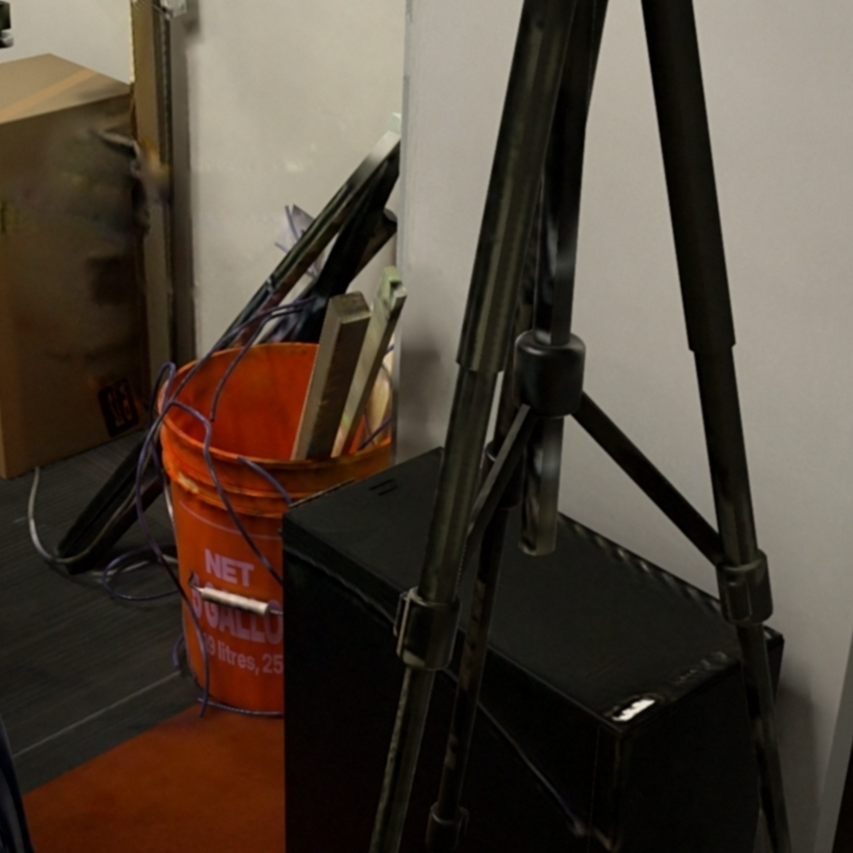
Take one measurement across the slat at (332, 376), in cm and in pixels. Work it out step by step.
Physical size ≈ 4.4 cm
Edge pixels: (312, 371), (351, 381)
Size in pixels = √((351 − 312)² + (381 − 371)²) = 40 px
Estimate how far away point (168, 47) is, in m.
2.425
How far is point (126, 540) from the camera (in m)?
2.482
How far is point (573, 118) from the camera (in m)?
0.967
